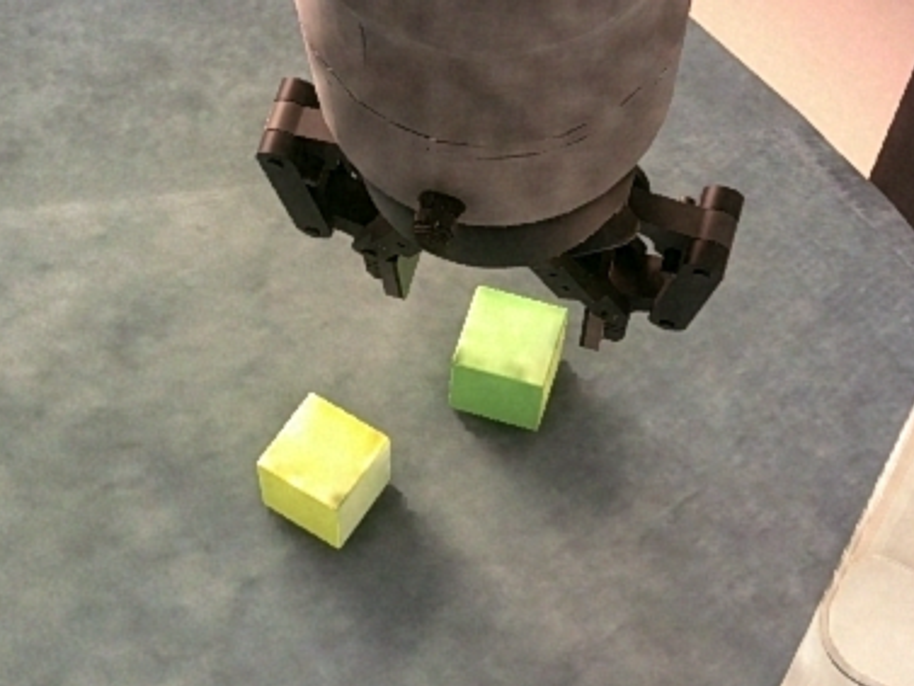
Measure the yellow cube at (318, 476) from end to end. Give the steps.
True size ~ 4.6 cm
Edge pixels: (291, 519), (357, 419)
Apparent size = sqrt((357 - 291)**2 + (519 - 419)**2) = 120 px
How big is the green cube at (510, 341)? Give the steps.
True size ~ 4.7 cm
Edge pixels: (489, 416), (523, 298)
Apparent size = sqrt((523 - 489)**2 + (416 - 298)**2) = 123 px
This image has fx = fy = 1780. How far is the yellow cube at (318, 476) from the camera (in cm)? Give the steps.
Distance = focal length * true size / apparent size = 1780 * 4.6 / 120 = 68.2 cm
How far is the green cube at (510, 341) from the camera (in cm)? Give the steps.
Distance = focal length * true size / apparent size = 1780 * 4.7 / 123 = 68.0 cm
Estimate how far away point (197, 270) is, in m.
0.703
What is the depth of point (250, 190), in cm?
72.0
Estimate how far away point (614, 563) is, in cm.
65.2
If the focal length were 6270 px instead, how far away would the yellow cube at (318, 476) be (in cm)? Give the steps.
Distance = focal length * true size / apparent size = 6270 * 4.6 / 120 = 240.3 cm
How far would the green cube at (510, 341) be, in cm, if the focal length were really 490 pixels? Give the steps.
Distance = focal length * true size / apparent size = 490 * 4.7 / 123 = 18.7 cm
